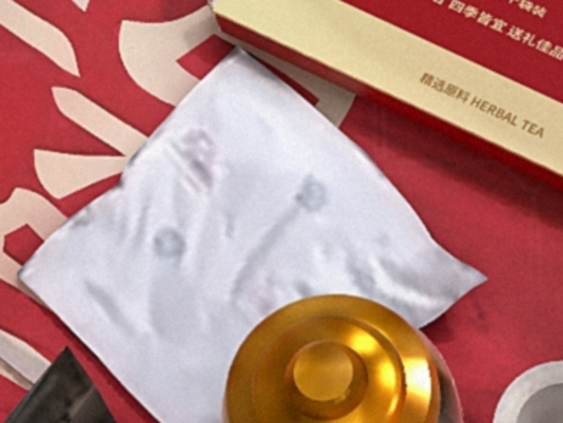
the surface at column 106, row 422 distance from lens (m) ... 2.42
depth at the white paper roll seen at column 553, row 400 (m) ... 2.35
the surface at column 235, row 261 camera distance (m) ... 2.49
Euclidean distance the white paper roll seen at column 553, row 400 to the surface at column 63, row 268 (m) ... 0.27
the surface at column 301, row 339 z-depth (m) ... 2.36
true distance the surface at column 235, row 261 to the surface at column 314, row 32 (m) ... 0.11
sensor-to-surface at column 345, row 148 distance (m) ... 2.50
